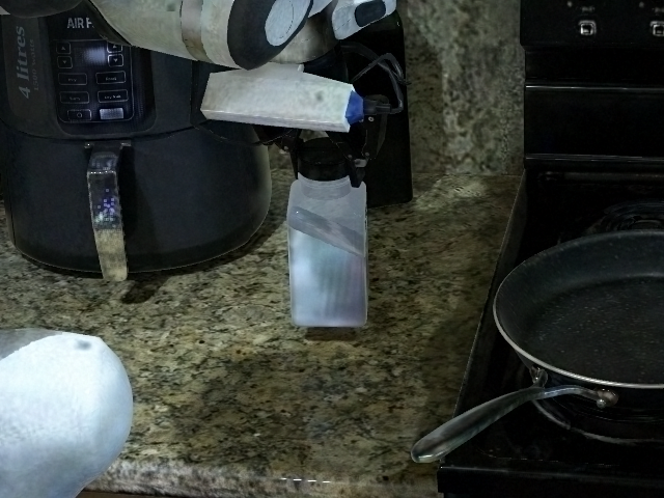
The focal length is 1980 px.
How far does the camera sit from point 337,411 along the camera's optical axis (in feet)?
6.04

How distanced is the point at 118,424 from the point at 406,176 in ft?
2.97

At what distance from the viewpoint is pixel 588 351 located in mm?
1773

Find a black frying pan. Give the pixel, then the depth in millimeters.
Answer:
[572, 328], 1810 millimeters

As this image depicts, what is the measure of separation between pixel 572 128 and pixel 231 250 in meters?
0.38

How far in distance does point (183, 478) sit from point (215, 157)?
15.71 inches

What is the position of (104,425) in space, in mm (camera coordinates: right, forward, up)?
(-151, 1312, -117)

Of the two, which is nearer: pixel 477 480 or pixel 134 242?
pixel 477 480

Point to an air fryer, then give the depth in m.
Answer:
[151,215], 2.042 m

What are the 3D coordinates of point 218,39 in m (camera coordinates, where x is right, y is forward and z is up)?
(-0.092, 1.605, 0.169)

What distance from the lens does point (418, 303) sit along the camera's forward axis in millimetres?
2004

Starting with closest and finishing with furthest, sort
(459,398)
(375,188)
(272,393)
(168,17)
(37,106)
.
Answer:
(168,17) < (459,398) < (272,393) < (37,106) < (375,188)

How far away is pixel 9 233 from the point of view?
2.14m

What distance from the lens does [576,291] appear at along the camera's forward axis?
186.5 cm

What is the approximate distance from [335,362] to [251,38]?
1.391ft

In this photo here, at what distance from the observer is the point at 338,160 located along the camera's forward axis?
184.7 cm

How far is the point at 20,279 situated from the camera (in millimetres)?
2109

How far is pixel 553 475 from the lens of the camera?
1628 millimetres

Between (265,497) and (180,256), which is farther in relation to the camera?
(180,256)
